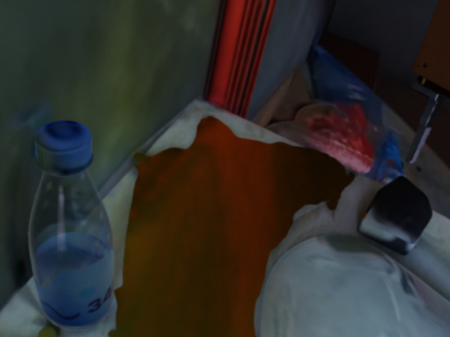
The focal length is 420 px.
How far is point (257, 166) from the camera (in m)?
0.453
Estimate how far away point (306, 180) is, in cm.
44.7
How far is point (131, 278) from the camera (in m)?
0.345
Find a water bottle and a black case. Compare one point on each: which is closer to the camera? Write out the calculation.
Water bottle: at (68, 270), depth ~ 25.1 cm
Black case: at (410, 216), depth ~ 40.5 cm
Comparison: 25.1 < 40.5
Answer: water bottle
